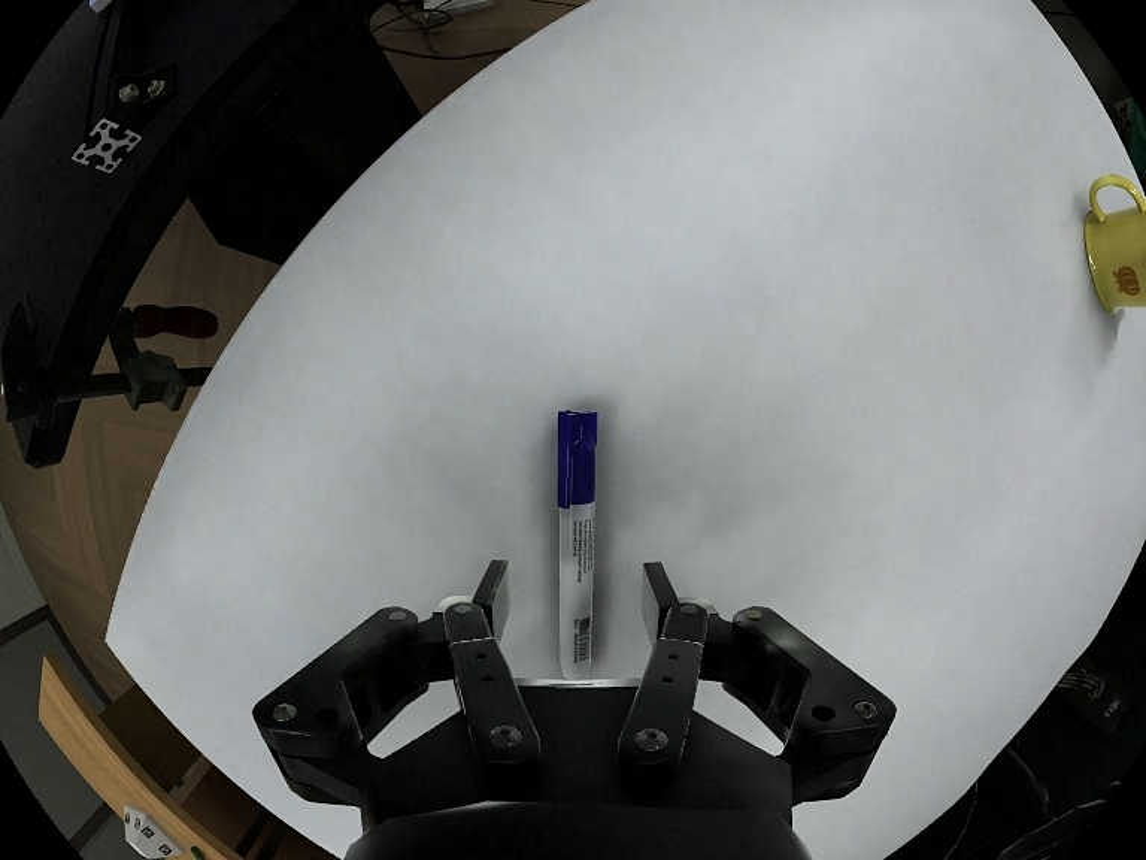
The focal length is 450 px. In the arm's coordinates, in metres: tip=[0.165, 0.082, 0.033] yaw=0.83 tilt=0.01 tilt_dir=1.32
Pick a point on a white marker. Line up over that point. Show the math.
White marker: at (572, 641)
Where the gripper would land: (575, 564)
Offset right in the picture ~ -0.002 m
Offset up in the picture ~ -0.041 m
Picture right, in the arm's axes = (cos(yaw), sin(yaw)) = (cos(0.83), sin(0.83)) = (0.675, 0.738)
Picture up, in the arm's axes = (-sin(yaw), cos(yaw)) = (-0.738, 0.675)
Move = offset right * picture right + offset up * picture up = -0.002 * (0.675, 0.738) + (-0.041) * (-0.738, 0.675) = (0.029, -0.029) m
Target = tip + move = (0.165, 0.082) + (0.029, -0.029) = (0.194, 0.053) m
Length of the move = sqrt(0.029**2 + (-0.029)**2) = 0.041 m
Lined up to begin with (within 0.02 m)? 0.041 >= 0.02, so no
